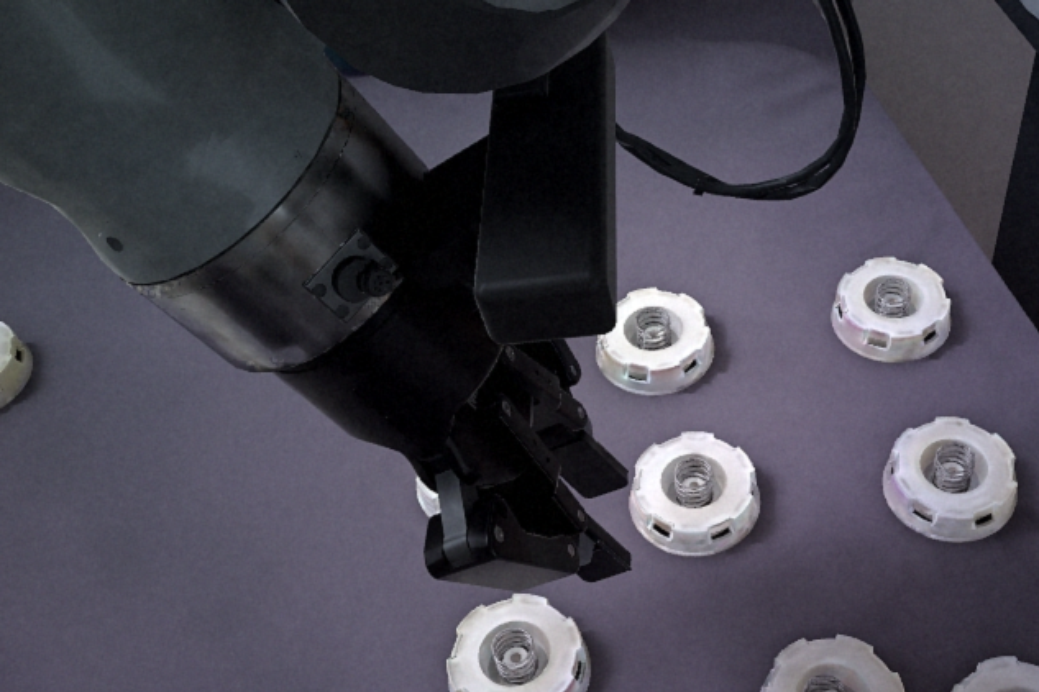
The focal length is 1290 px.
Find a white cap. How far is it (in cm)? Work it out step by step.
Position in the image: (734, 476)
Edges: (630, 494), (759, 494)
Apparent span = 759 - 630 = 129 px
True span ≈ 6.5 cm
Distance from the camera = focal length · true span / apparent span = 1290 · 6.5 / 129 = 65.0 cm
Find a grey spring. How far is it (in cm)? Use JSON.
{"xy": [706, 481], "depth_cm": 62.9}
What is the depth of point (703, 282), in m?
0.751
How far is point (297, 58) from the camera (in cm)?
35.8
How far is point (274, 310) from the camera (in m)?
0.366
